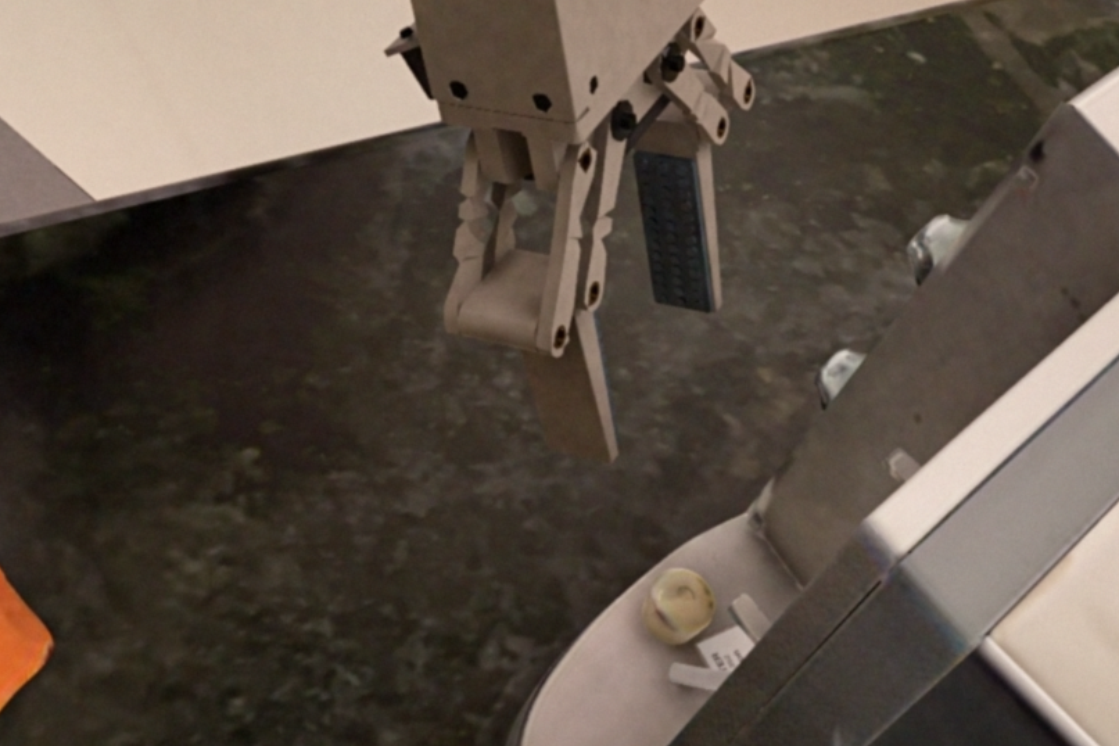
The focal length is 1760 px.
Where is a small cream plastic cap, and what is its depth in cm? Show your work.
Position in the image: (669, 621)
Edge pixels: (650, 632), (703, 579)
Size in pixels = sqrt((703 - 650)**2 + (632 - 579)**2) = 75 px
Real size ~ 2.4 cm
Depth = focal length * real size / size in pixels = 1760 * 2.4 / 75 = 56.3 cm
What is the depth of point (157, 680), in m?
0.558
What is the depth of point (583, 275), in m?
0.439
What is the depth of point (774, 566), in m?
0.601
